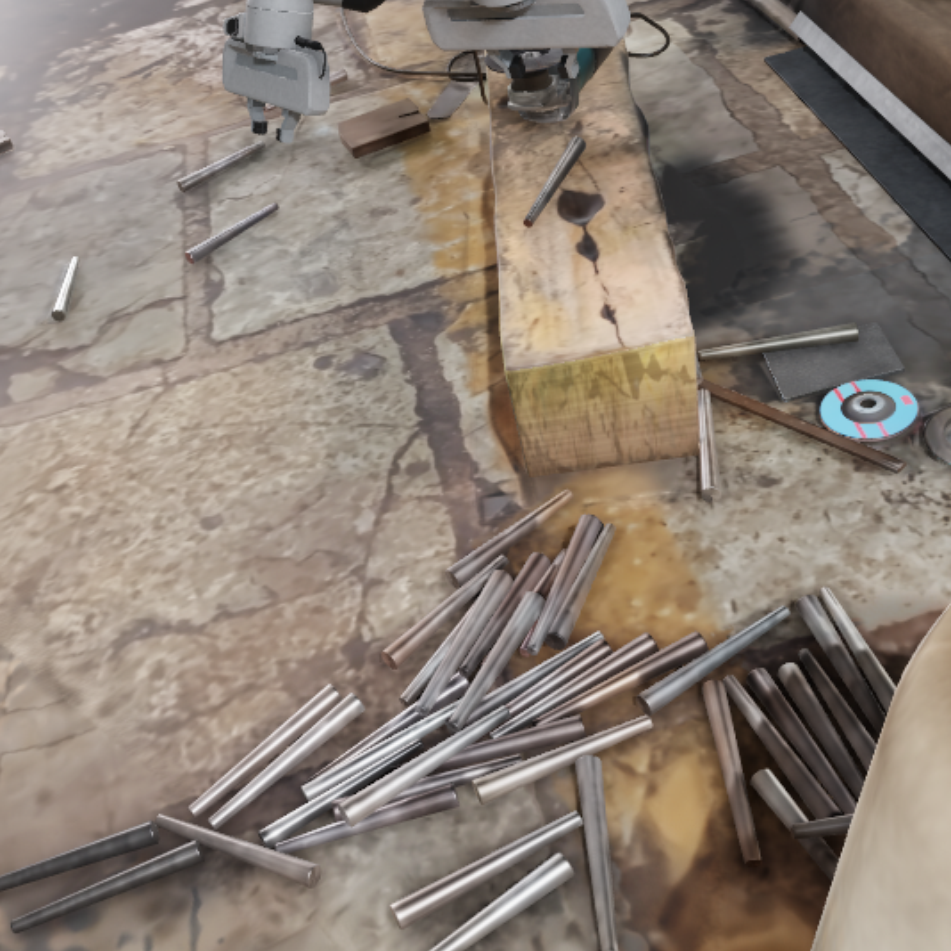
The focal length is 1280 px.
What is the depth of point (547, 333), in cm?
119.4
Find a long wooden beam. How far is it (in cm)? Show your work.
Position in the image: (595, 259)
Opposite edges: (498, 268), (673, 245)
Apparent size = √((673 − 498)² + (268 − 245)²) = 177 px
Physical size ≈ 17.2 cm
Depth = focal length × physical size ÷ apparent size = 1280 × 17.2 ÷ 177 = 124.4 cm
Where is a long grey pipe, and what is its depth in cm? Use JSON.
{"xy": [764, 4], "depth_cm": 189.2}
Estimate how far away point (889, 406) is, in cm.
118.4
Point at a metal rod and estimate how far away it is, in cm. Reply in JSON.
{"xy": [479, 750], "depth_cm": 99.4}
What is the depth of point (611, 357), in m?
1.148
